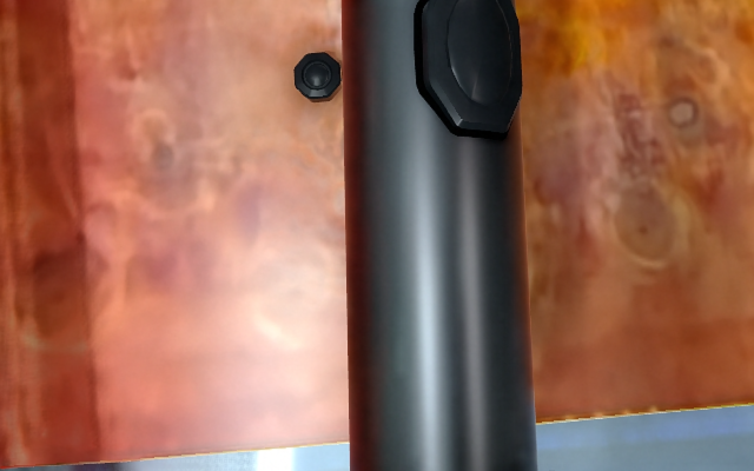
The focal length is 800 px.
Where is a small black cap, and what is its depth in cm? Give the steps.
Location: (313, 85)
Edge pixels: (315, 53), (320, 102)
Apparent span = √((320 − 315)² + (102 − 53)²) = 49 px
Real span ≈ 1.5 cm
Distance = focal length × real span ÷ apparent span = 800 × 1.5 ÷ 49 = 24.5 cm
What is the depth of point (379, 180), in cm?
10.6
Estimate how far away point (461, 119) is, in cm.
10.3
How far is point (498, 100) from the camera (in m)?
0.10
